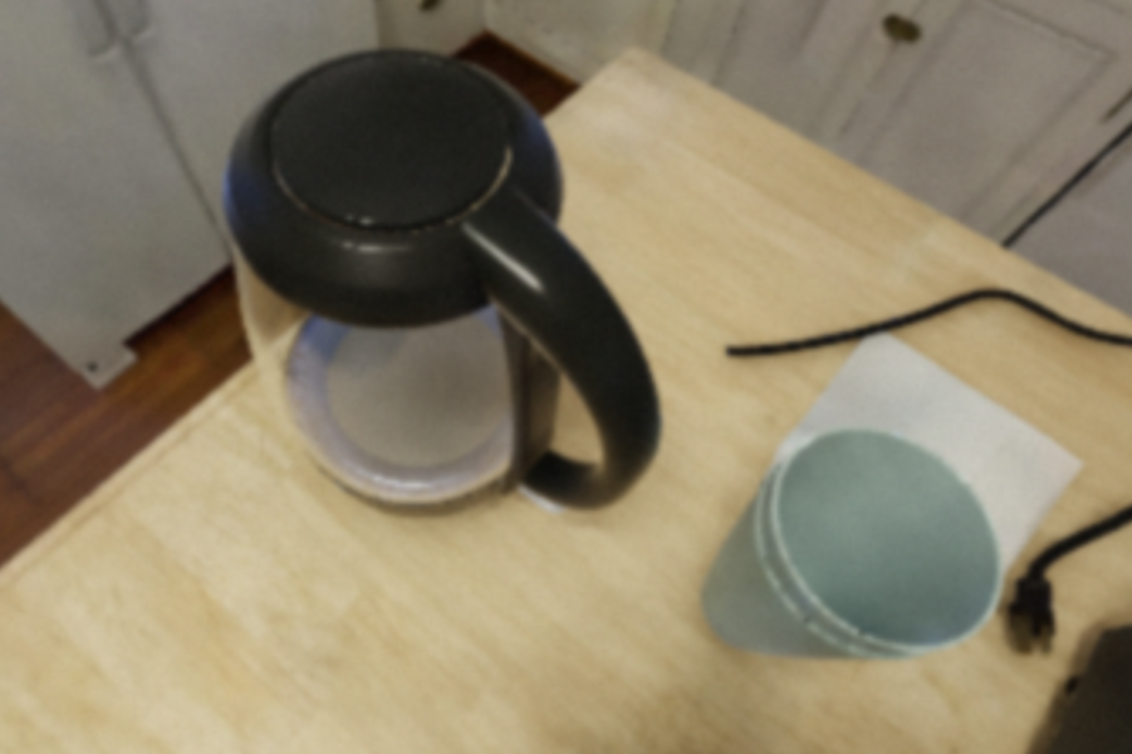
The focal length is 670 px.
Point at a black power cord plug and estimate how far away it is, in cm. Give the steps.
Pixel: (1039, 590)
Opposite edges: (1027, 565), (1033, 641)
Span in pixels = √((1033 − 1027)² + (641 − 565)²) = 76 px
True span ≈ 4.3 cm
Distance from the camera = focal length × true span ÷ span in pixels = 670 × 4.3 ÷ 76 = 37.9 cm
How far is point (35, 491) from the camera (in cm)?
132.3
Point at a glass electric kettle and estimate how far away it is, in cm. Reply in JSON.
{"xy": [420, 336], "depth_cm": 23.4}
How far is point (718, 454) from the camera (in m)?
0.43
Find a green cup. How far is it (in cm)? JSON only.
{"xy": [887, 502], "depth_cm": 30.2}
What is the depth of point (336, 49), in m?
1.33
